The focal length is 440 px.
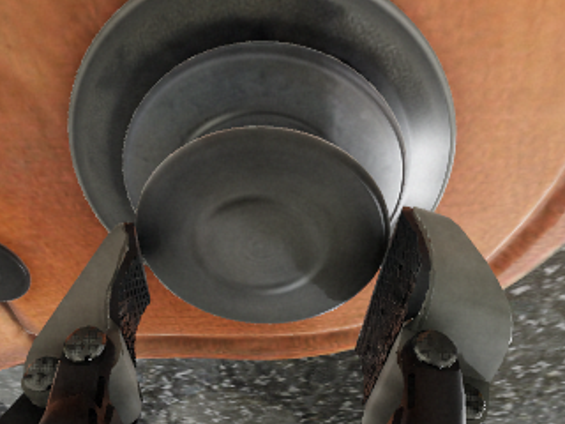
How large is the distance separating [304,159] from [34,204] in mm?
122

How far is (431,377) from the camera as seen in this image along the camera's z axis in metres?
0.07

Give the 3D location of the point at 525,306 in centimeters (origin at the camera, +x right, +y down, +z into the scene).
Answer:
(15.6, 6.3, 28.7)

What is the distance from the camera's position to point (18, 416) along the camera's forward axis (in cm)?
8.1

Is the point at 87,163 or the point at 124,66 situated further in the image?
the point at 87,163

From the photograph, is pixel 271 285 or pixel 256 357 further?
pixel 256 357

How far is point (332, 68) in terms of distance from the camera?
0.13m

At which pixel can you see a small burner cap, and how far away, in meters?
(237, 227), 0.126 meters

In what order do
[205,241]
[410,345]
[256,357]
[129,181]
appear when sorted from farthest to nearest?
[256,357]
[129,181]
[205,241]
[410,345]

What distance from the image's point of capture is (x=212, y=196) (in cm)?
11.9

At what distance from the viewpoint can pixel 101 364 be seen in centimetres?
7.8

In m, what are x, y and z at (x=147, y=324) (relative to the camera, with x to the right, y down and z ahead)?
(-0.071, 0.059, 0.219)

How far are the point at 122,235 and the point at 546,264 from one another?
0.813 ft

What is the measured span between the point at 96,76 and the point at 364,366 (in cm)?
12.1

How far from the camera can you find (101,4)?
130 mm

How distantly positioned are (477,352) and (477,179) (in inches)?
3.68

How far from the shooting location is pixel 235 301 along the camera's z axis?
0.14m

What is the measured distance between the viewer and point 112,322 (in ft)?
0.31
